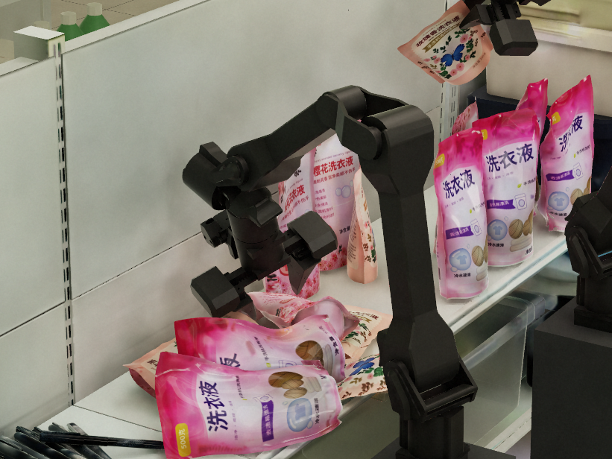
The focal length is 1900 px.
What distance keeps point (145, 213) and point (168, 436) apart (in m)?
0.312

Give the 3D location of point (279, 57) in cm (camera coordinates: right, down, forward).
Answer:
(-3.5, -23.0, 253.8)

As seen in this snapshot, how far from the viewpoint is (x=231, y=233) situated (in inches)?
92.23

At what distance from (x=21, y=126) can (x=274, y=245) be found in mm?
367

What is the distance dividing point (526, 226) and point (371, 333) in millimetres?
344

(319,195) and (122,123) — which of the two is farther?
(319,195)

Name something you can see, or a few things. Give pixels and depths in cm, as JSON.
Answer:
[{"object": "standing magenta pouch", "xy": [573, 141], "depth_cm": 277.6}, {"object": "peach pouch", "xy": [443, 58], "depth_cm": 260.9}]

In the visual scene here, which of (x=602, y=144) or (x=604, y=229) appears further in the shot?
(x=602, y=144)

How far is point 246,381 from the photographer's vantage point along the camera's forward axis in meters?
2.247

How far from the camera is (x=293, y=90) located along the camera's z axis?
258.6cm

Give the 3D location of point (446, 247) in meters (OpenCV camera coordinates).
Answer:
(0.189, 0.023, 2.549)

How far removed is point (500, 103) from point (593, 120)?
0.201m

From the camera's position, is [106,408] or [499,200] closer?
[106,408]

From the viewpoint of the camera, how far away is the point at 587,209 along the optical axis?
2.446 metres

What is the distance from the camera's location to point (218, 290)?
7.670 ft

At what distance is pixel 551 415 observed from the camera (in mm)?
2526

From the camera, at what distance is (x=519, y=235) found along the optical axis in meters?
2.671

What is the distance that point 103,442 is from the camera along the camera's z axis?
2179 millimetres
